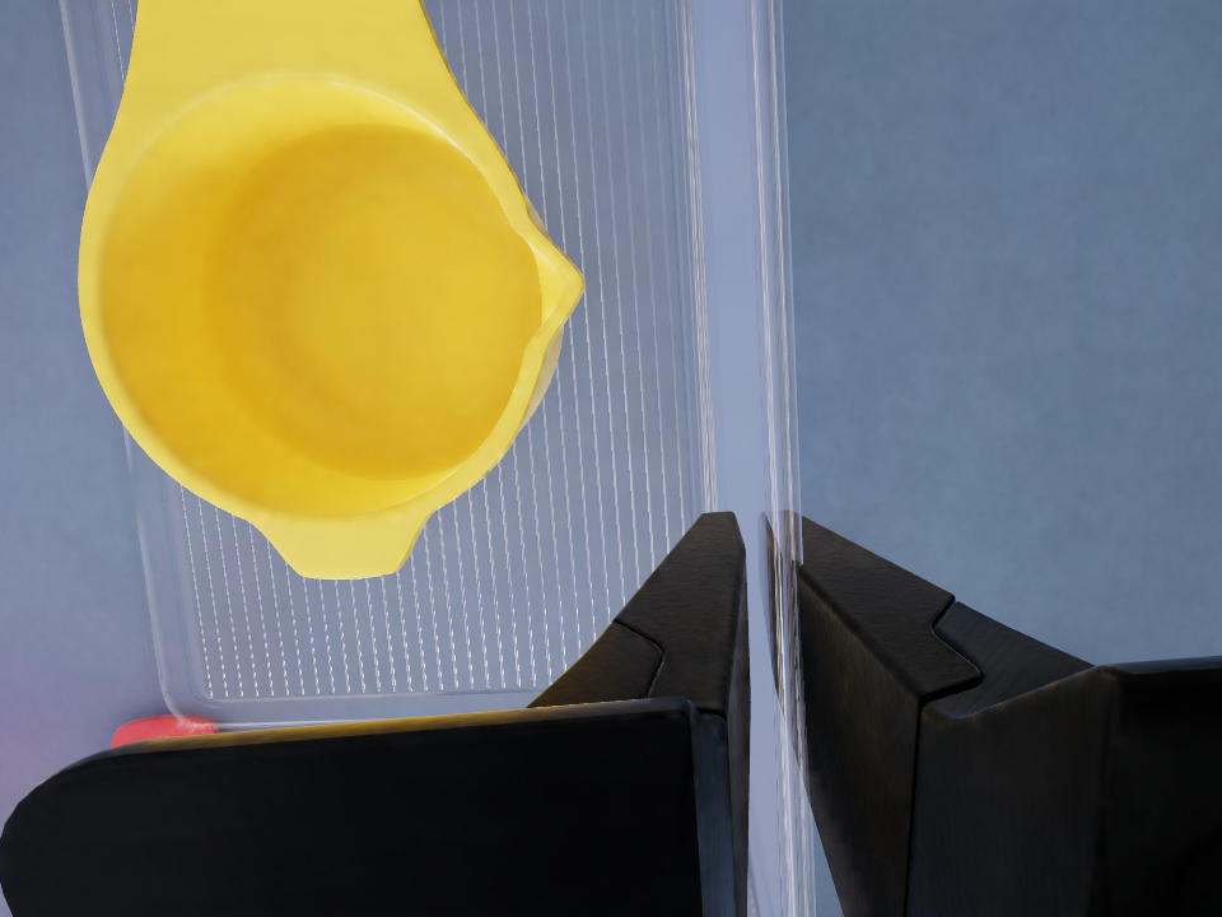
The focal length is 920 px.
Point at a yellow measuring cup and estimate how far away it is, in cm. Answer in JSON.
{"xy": [292, 362], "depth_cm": 17.9}
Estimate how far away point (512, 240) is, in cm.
17.4
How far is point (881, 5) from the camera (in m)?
0.214
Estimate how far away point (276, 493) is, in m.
0.152
